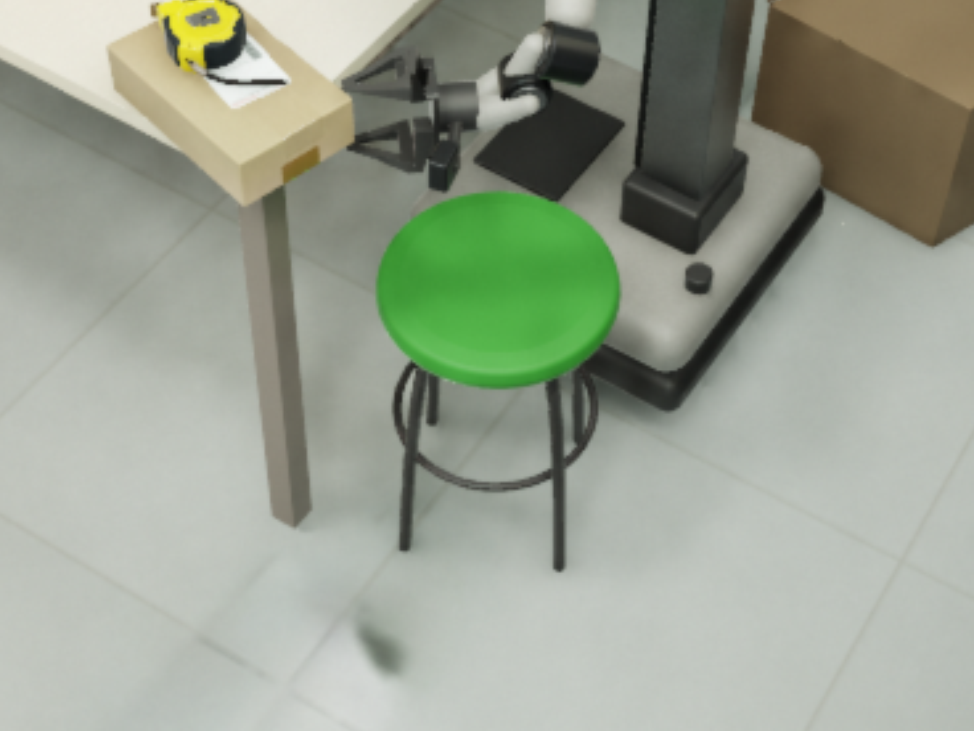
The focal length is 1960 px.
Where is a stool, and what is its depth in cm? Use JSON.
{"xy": [512, 292], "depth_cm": 239.2}
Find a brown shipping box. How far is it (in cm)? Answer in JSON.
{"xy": [279, 146], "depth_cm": 207.2}
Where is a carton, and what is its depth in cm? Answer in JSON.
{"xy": [967, 78], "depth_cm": 291.9}
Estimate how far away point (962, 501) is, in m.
2.770
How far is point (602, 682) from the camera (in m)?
2.540
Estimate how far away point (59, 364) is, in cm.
284.5
